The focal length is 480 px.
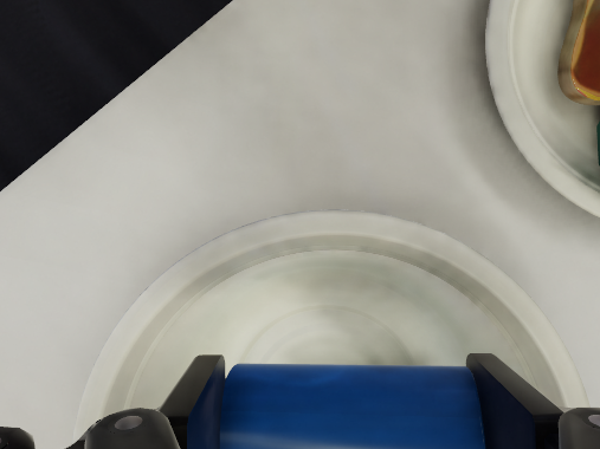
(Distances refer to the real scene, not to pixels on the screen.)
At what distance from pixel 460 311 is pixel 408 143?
0.072 m

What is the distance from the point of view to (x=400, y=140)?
7.85 inches

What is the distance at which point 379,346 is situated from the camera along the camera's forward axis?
0.199 meters

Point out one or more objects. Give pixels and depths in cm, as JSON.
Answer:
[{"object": "long blue block", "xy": [266, 417], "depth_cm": 11.4}]

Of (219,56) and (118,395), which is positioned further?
(219,56)

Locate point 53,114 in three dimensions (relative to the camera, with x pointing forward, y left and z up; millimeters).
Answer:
(955, 486, 220)

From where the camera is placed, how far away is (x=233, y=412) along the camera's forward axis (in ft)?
0.380

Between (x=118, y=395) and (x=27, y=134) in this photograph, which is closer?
(x=118, y=395)

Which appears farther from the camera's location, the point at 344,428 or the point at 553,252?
the point at 553,252

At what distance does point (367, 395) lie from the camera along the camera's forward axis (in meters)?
0.113

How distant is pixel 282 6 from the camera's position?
198mm

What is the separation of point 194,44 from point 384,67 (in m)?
0.080

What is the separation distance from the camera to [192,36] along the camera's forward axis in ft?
0.655

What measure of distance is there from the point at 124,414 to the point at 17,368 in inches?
6.24

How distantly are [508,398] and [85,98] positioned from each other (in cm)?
101.5

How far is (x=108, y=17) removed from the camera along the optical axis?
0.944m

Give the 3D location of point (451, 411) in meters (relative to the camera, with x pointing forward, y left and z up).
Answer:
(0.108, -0.033, -0.041)

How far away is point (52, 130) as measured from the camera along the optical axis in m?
0.956
